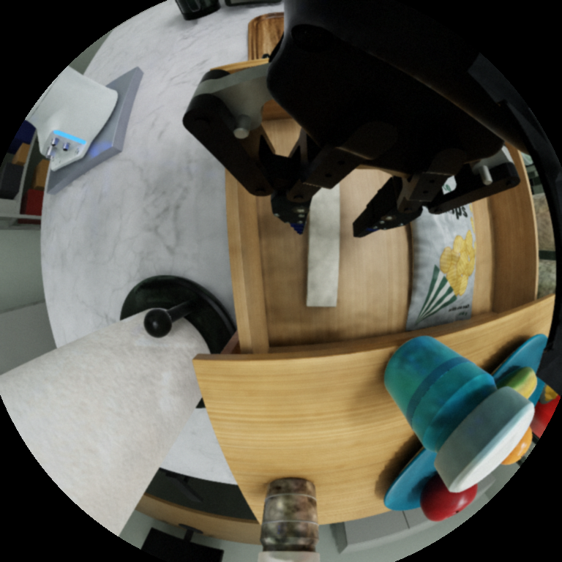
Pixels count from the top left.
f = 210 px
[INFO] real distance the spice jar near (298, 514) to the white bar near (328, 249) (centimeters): 22.8
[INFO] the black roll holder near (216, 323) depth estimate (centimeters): 24.8
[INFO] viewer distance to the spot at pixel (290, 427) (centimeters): 11.3
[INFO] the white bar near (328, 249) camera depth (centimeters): 19.1
